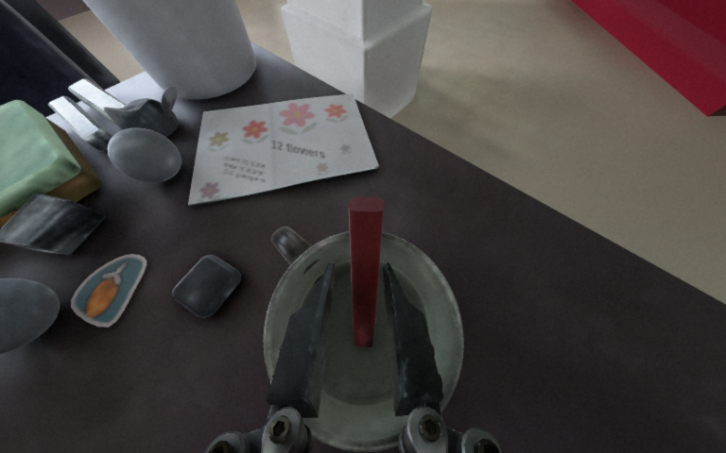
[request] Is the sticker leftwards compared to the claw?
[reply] yes
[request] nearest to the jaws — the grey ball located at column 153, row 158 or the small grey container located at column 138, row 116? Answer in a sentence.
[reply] It's the grey ball.
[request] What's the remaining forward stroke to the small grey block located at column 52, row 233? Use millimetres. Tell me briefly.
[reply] About 74 mm, forward only.
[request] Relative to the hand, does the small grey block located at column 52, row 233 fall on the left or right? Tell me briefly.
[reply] Left, I think.
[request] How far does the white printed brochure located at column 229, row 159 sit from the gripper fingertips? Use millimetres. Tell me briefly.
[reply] Something like 237 mm.
